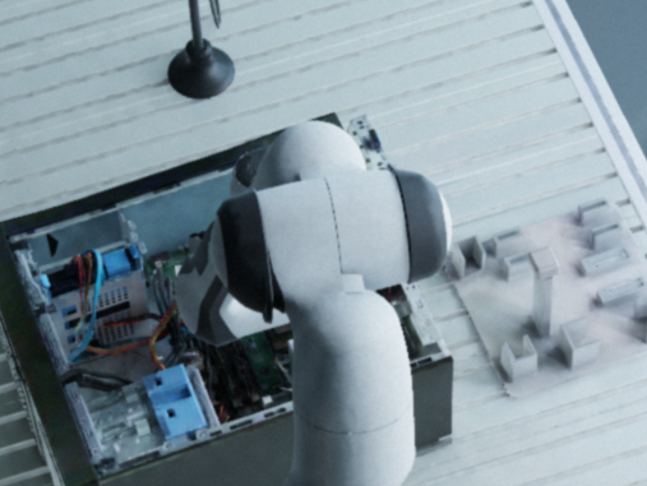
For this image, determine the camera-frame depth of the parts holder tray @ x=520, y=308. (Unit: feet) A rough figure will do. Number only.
11

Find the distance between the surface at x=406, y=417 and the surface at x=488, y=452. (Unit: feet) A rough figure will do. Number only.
2

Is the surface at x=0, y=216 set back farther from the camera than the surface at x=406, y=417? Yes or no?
Yes

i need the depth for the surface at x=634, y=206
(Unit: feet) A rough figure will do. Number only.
11

